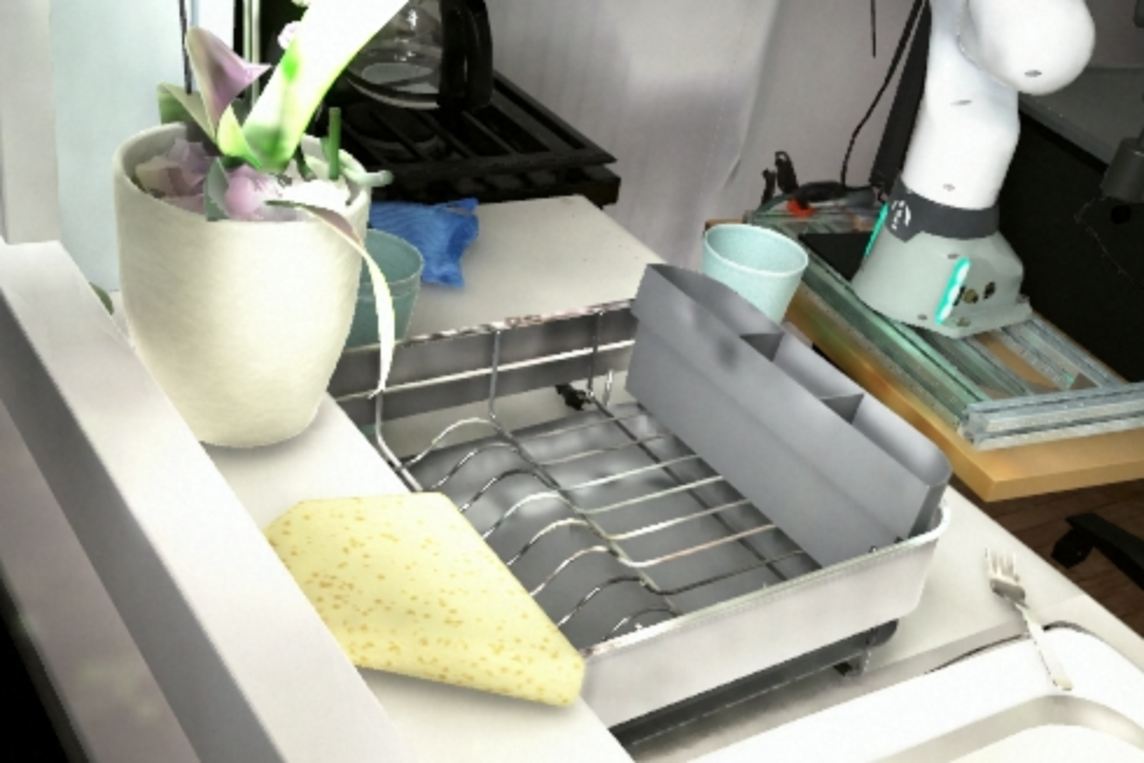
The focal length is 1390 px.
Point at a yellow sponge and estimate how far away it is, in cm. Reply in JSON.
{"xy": [416, 617], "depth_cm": 47.4}
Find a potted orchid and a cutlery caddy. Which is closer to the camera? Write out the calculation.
Potted orchid: at (213, 323), depth ≈ 51.5 cm
Cutlery caddy: at (853, 477), depth ≈ 89.7 cm
Depths: 51.5 < 89.7
Closer to the camera: potted orchid
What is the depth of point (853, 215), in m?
1.843
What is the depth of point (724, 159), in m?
2.770
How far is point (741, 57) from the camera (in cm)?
263.3
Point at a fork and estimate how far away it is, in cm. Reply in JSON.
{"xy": [1058, 673], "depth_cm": 94.5}
